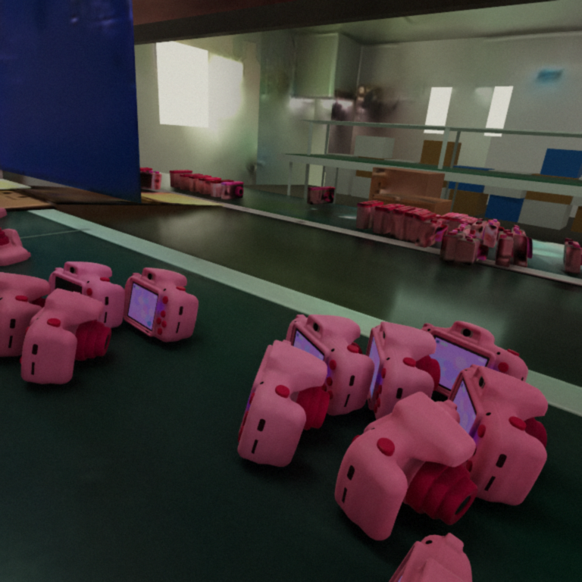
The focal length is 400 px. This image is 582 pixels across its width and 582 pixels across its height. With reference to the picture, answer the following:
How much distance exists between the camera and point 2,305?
0.301 m

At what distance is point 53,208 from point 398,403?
2.847ft

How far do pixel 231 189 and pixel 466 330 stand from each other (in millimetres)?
1072

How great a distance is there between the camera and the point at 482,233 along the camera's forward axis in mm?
884

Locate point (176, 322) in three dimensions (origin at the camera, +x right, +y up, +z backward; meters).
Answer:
(-0.097, -0.027, -0.340)

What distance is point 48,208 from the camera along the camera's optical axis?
2.716ft

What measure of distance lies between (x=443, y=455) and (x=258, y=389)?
98 mm

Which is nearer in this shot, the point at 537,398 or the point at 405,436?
the point at 405,436

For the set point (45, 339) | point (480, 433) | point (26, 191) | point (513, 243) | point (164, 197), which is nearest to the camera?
point (480, 433)

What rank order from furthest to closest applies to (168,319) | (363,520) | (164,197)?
1. (164,197)
2. (168,319)
3. (363,520)

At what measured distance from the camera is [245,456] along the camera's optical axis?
225 mm

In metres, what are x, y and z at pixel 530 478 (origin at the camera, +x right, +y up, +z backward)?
(0.120, -0.094, -0.201)

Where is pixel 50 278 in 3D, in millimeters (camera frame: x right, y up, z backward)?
(-226, 12, -377)

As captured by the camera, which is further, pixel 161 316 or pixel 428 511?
pixel 161 316

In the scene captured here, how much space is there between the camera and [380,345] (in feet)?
0.920

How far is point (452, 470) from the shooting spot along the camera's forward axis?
19.1 cm

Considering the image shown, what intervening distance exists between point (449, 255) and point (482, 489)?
594 mm

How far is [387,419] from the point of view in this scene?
0.204 meters

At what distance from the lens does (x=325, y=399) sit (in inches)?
9.85

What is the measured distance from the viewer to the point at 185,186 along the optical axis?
1.379 meters

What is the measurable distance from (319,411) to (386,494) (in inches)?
3.06

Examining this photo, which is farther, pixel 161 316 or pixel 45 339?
pixel 161 316

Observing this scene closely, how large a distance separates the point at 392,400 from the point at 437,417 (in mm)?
59
